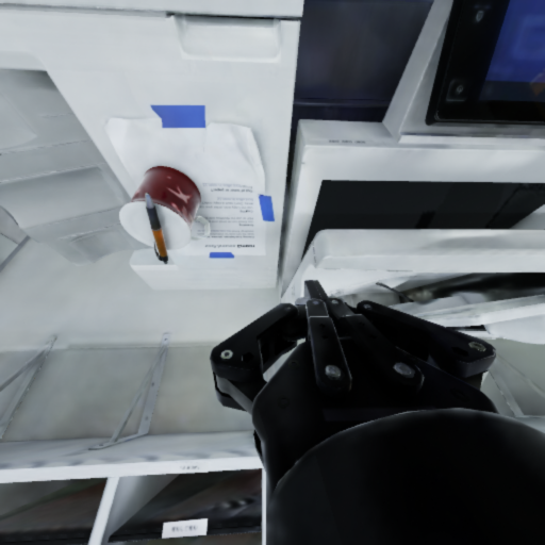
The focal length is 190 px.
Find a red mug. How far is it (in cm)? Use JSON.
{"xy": [168, 184], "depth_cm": 27.6}
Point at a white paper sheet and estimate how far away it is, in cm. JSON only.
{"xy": [183, 133], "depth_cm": 26.1}
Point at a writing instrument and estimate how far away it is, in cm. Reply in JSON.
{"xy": [152, 213], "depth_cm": 24.1}
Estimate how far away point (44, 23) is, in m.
0.183
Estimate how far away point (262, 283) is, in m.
0.604
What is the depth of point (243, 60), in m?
0.207
